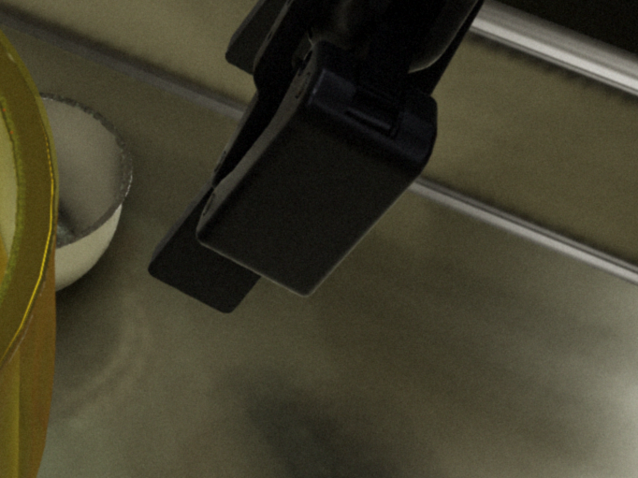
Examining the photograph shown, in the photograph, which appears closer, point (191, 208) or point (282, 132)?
point (282, 132)

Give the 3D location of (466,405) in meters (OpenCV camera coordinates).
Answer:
(0.037, 0.042, 0.627)

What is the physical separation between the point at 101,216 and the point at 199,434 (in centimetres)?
7.1

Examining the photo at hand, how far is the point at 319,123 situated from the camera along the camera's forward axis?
470mm

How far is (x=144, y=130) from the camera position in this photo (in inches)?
27.13

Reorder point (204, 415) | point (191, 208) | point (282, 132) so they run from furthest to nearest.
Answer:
point (204, 415) → point (191, 208) → point (282, 132)

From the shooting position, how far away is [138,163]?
681 millimetres

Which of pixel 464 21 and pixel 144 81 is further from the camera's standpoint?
pixel 144 81

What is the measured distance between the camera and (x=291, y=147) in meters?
0.477

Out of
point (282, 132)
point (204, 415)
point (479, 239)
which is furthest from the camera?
point (479, 239)

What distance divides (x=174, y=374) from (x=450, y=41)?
0.552 feet

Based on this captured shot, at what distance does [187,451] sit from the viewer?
614 mm

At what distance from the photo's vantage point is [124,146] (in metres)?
0.640

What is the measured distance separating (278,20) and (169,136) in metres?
0.174

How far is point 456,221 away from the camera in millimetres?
670

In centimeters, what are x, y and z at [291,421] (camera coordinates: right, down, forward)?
(-0.7, 4.6, 62.1)

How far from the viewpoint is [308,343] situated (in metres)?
0.639

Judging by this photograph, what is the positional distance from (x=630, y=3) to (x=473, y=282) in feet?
1.761

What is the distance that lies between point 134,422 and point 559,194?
13.1 cm

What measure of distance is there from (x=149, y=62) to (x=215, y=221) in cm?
20.8

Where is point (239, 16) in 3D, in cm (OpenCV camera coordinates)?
(-2.2, -6.1, 68.1)

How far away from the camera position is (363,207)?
0.486m

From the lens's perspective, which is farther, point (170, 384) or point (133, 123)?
point (133, 123)
